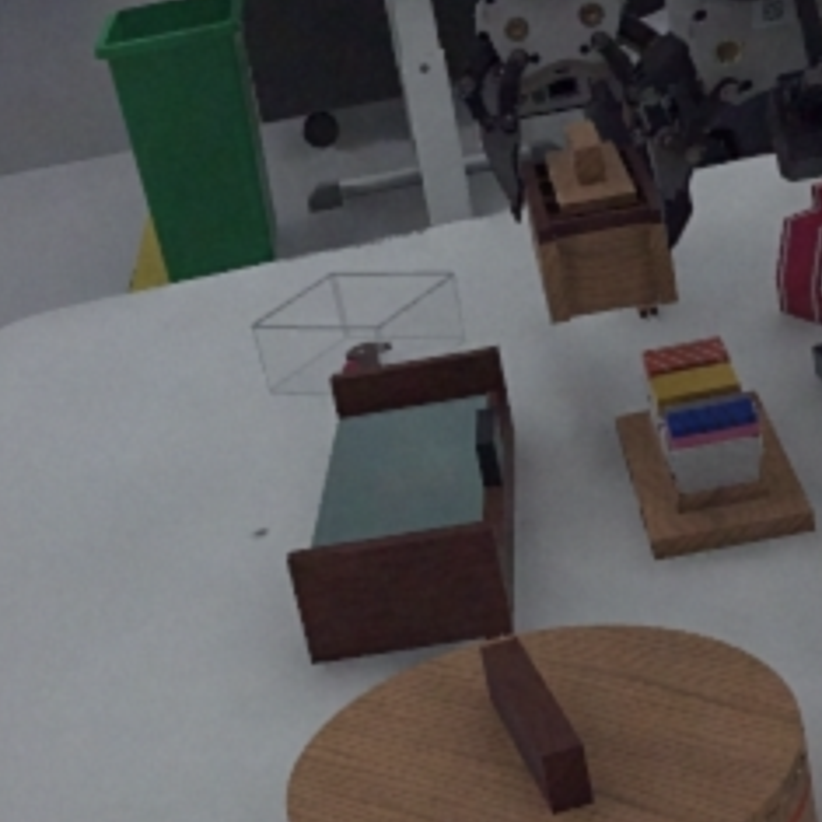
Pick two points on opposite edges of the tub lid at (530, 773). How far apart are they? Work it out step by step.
True size: about 17.4 cm
Edges: (287, 814), (804, 728)
Size in the image = sqrt((804 - 287)^2 + (814 - 728)^2) = 524 px
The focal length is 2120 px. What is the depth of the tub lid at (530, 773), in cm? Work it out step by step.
Depth = focal length * true size / size in the image = 2120 * 17.4 / 524 = 70.4 cm
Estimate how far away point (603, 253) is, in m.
1.01
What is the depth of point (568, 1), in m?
1.09
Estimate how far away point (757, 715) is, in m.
0.71
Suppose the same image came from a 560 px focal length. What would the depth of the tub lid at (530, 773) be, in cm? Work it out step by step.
Depth = focal length * true size / size in the image = 560 * 17.4 / 524 = 18.6 cm
